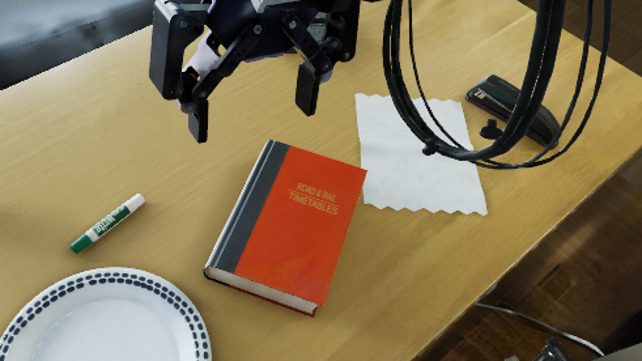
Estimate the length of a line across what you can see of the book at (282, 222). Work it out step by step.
Actual size ≈ 16.0 cm
Endpoints: (235, 205), (343, 245)
Size in pixels = √((343 − 235)² + (245 − 205)²) = 115 px
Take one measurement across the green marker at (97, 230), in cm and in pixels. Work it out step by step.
Actual size ≈ 12.4 cm
Endpoints: (72, 250), (142, 197)
Size in pixels = √((142 − 72)² + (250 − 197)²) = 88 px
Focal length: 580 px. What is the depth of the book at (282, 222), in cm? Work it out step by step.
Distance = focal length × actual size ÷ size in pixels = 580 × 16.0 ÷ 115 = 80.7 cm
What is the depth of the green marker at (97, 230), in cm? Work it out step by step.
Distance = focal length × actual size ÷ size in pixels = 580 × 12.4 ÷ 88 = 81.7 cm
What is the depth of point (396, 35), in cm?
38.9
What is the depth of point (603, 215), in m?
1.855
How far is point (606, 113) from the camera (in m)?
1.047
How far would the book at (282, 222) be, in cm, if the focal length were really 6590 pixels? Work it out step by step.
Distance = focal length × actual size ÷ size in pixels = 6590 × 16.0 ÷ 115 = 916.9 cm
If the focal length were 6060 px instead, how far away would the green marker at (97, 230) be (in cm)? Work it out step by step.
Distance = focal length × actual size ÷ size in pixels = 6060 × 12.4 ÷ 88 = 853.9 cm
